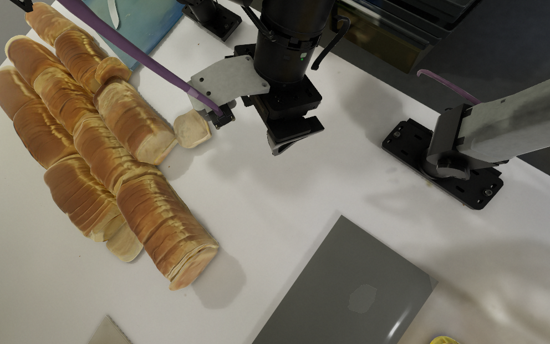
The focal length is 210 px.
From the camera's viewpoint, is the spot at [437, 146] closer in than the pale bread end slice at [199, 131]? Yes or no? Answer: yes
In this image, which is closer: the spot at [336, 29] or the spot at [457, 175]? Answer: the spot at [457, 175]
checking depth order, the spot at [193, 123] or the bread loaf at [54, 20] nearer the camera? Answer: the spot at [193, 123]
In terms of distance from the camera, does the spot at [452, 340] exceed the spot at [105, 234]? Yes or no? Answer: no
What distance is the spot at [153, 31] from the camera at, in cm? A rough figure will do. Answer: 69cm
